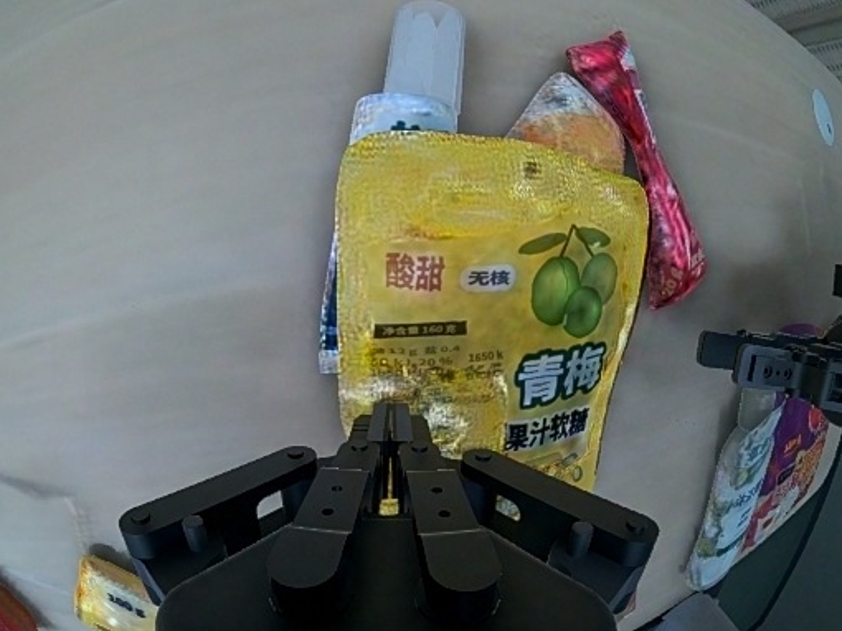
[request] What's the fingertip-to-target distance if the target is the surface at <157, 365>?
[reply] 0.130 metres.
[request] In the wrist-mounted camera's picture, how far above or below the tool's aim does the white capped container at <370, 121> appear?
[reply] Up 0.125 metres.
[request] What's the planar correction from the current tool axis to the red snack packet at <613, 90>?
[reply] Right 0.121 metres, up 0.168 metres.
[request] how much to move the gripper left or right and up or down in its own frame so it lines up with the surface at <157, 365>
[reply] Left 0.123 metres, up 0.017 metres.
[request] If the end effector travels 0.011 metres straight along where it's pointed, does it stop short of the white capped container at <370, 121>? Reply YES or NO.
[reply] YES.
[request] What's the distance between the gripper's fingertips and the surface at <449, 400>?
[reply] 0.044 metres.
